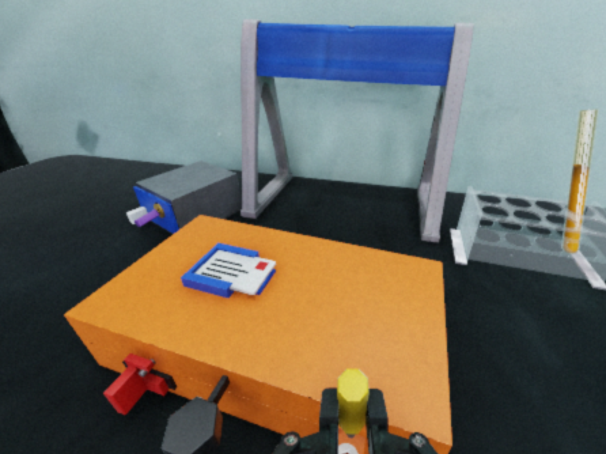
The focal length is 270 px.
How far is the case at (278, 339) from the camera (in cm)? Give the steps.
True size: about 27.6 cm
Edge pixels: (87, 346), (445, 333)
Size in the image = sqrt((445 - 87)^2 + (346 - 333)^2) = 358 px
Depth = focal length * true size / size in the image = 270 * 27.6 / 358 = 20.8 cm
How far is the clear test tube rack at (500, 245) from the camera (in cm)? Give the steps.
True size: about 9.7 cm
Edge pixels: (535, 270), (548, 198)
Size in the image = sqrt((548 - 535)^2 + (270 - 198)^2) = 73 px
Depth = focal length * true size / size in the image = 270 * 9.7 / 73 = 35.9 cm
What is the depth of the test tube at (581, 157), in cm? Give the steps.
True size: about 12.2 cm
Edge pixels: (575, 213), (588, 110)
Size in the image = sqrt((588 - 575)^2 + (213 - 110)^2) = 104 px
Depth = focal length * true size / size in the image = 270 * 12.2 / 104 = 31.7 cm
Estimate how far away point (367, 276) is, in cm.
24.5
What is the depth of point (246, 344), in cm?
18.8
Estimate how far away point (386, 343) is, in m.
0.191
